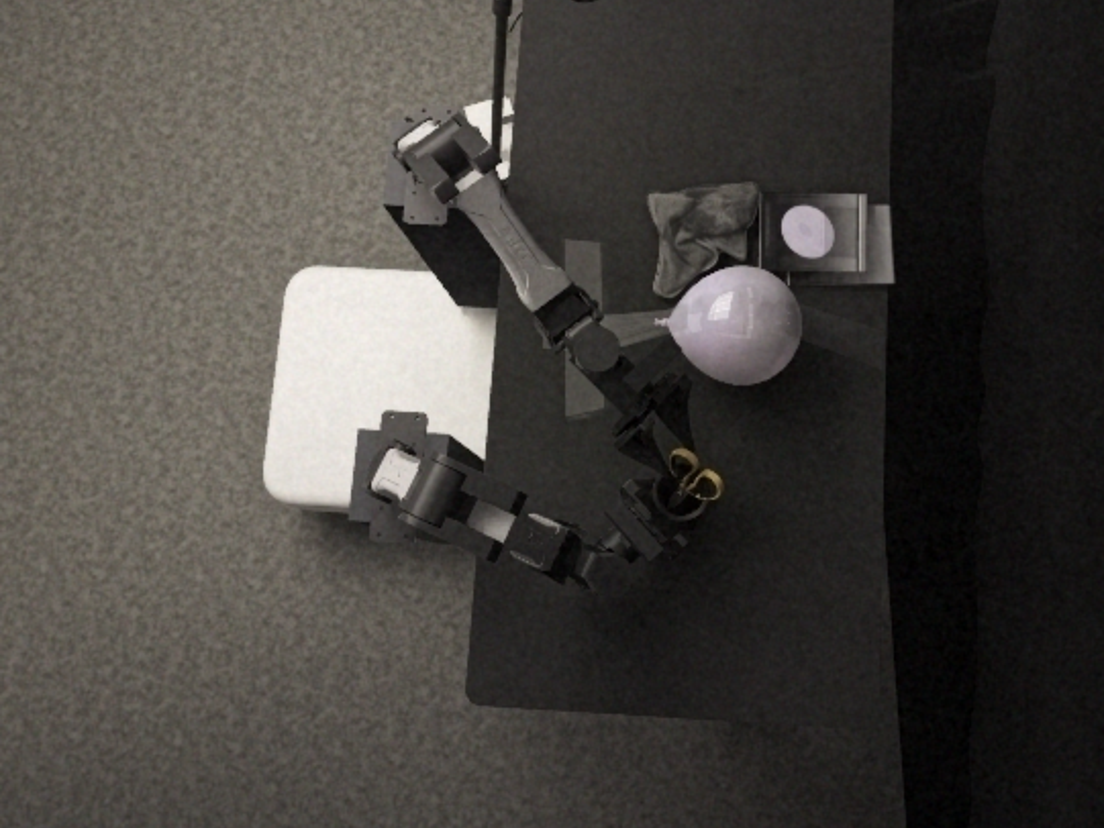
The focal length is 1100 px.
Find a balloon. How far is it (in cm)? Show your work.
Location: (725, 341)
Edges: (698, 282), (783, 368)
Apparent span = √((783 - 698)² + (368 - 282)²) = 121 px
Real span ≈ 17.3 cm
Distance = focal length · real span / apparent span = 1100 · 17.3 / 121 = 157.3 cm
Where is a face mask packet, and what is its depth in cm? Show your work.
Location: (807, 245)
Edges: (759, 232), (859, 232)
Apparent span = 859 - 759 = 100 px
Real span ≈ 15.4 cm
Distance = focal length · real span / apparent span = 1100 · 15.4 / 100 = 169.4 cm
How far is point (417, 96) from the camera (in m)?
2.656
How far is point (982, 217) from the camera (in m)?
2.424
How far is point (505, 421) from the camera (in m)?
1.668
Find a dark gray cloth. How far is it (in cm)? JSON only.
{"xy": [698, 223], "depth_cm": 170.5}
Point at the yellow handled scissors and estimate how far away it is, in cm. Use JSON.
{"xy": [680, 490], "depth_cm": 155.6}
